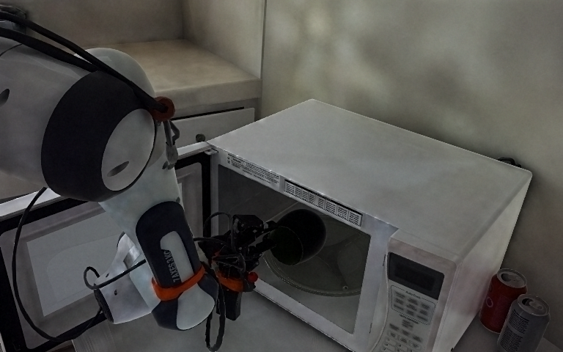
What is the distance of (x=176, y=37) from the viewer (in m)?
2.034

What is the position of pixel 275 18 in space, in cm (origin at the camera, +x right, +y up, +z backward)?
(-1.9, 47.6, -151.7)

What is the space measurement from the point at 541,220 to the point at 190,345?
0.709 metres

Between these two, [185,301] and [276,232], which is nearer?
[185,301]

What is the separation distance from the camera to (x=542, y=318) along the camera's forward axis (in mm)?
879

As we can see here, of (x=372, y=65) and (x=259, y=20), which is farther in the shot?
(x=259, y=20)

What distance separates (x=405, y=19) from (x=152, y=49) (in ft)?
3.517

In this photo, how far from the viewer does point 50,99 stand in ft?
1.161

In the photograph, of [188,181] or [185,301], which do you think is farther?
[188,181]

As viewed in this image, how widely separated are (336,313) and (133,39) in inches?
56.79

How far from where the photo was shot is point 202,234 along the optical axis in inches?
40.99

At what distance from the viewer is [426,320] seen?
745 mm

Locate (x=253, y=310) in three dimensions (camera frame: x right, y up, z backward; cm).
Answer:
(-5.7, -27.1, -101.0)

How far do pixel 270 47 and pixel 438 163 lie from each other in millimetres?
801

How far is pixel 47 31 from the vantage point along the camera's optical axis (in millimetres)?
376

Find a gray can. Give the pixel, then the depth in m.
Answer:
(521,317), 0.889 m

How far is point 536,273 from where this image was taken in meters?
1.004

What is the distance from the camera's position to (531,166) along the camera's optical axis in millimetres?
959
